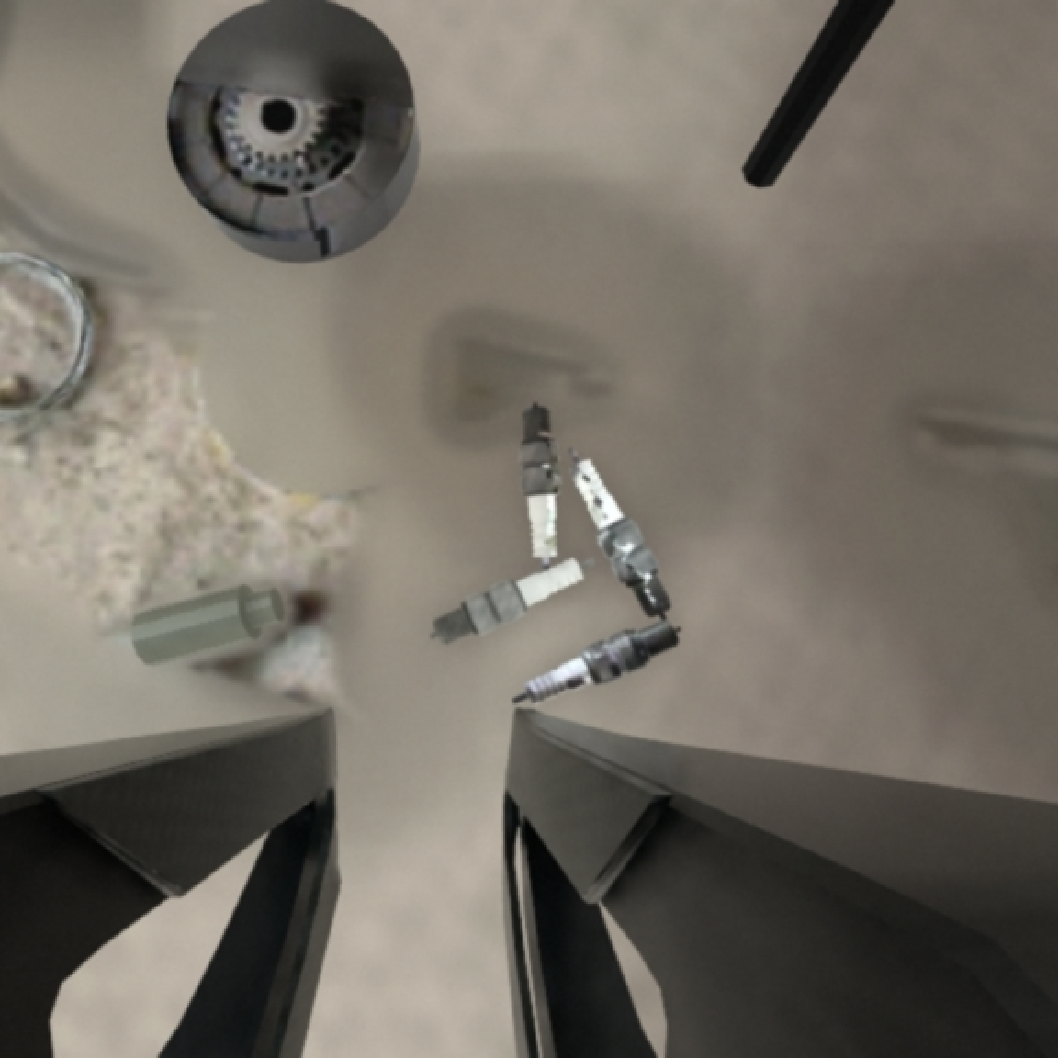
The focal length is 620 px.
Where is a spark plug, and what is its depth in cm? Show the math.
Position in the image: (542, 461)
Edges: (539, 406), (539, 556)
Span in pixels = 556 - 406 = 150 px
Real span: about 6.7 cm
Depth = focal length * real span / span in pixels = 620 * 6.7 / 150 = 27.7 cm
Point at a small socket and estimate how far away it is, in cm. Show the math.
Position in the image: (175, 638)
Edges: (132, 642), (282, 603)
Span in pixels = sqrt((282 - 132)^2 + (642 - 603)^2) = 155 px
Real span: about 6.6 cm
Depth = focal length * real span / span in pixels = 620 * 6.6 / 155 = 26.4 cm
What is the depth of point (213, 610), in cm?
27.3
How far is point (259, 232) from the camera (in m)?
0.284
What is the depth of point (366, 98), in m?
0.285
